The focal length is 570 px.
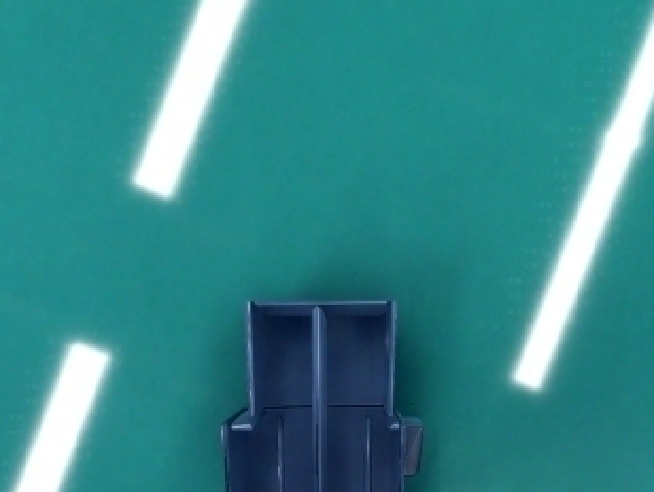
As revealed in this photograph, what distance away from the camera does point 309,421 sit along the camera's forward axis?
163mm

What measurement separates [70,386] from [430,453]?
0.383 ft

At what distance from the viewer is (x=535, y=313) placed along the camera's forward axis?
0.588ft

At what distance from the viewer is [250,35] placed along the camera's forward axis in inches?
7.43

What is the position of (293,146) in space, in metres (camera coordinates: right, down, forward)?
(-0.010, -0.030, 0.186)

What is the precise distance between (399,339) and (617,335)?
7.0 cm

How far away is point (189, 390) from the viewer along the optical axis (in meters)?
0.180

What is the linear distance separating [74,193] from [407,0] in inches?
4.74

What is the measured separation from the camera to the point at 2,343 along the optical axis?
0.183 meters

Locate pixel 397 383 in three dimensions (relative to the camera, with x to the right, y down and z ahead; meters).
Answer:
(0.023, 0.044, 0.179)

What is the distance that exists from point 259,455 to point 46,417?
73mm

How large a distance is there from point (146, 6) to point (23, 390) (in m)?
0.127

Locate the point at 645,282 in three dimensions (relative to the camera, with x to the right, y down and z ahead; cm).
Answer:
(10.2, 1.2, 17.9)

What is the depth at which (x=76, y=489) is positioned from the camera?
17.9cm

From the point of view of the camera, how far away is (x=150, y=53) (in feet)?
0.621

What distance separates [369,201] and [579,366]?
0.085 metres

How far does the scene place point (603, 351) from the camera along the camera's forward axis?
0.583 ft

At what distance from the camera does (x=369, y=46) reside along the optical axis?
0.188 metres
